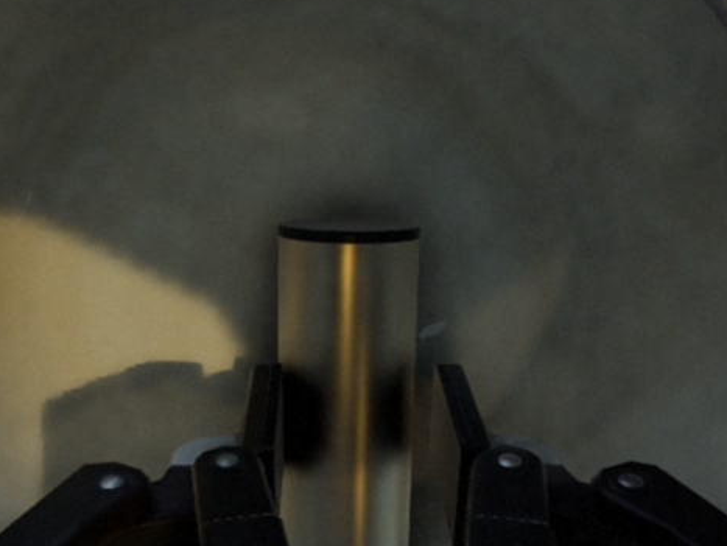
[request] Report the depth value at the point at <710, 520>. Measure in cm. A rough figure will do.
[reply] 13 centimeters.
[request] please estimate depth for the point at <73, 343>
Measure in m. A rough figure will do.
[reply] 0.20 meters.
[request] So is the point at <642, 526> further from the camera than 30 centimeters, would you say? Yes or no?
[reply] No.
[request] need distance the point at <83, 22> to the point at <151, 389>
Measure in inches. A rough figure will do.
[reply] 3 inches.
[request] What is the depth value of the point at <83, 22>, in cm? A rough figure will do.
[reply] 18 centimeters.
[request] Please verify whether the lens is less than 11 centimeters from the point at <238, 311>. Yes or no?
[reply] No.
